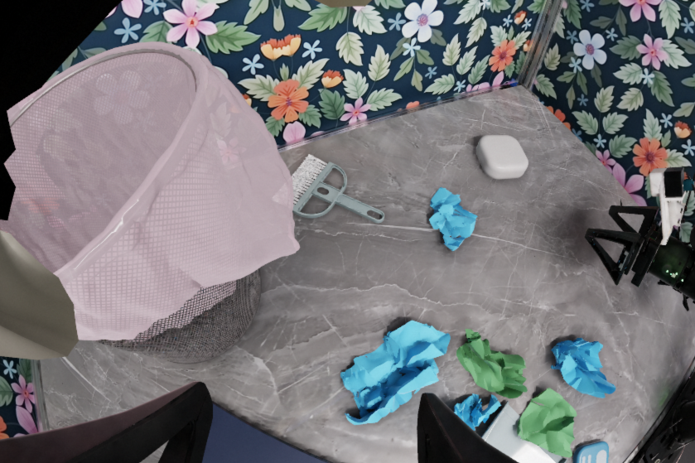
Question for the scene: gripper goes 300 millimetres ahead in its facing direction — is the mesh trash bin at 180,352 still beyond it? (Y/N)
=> N
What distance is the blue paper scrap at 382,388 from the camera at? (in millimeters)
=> Close to 324 millimetres.
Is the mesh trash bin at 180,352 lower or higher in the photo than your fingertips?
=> The mesh trash bin at 180,352 is higher in the photo.
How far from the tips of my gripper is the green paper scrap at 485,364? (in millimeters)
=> Looks like 341 millimetres.
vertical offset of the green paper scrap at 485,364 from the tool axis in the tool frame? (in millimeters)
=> Move 179 millimetres down.
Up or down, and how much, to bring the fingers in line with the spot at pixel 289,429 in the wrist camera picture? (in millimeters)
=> Estimate: 233 millimetres down.
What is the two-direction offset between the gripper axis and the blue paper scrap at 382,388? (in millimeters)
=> The alignment correction needed for the blue paper scrap at 382,388 in the end effector's frame is 44 millimetres right and 192 millimetres down.
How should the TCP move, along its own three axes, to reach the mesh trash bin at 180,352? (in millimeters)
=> It's 164 millimetres left, 124 millimetres down and 176 millimetres forward in the gripper's frame.
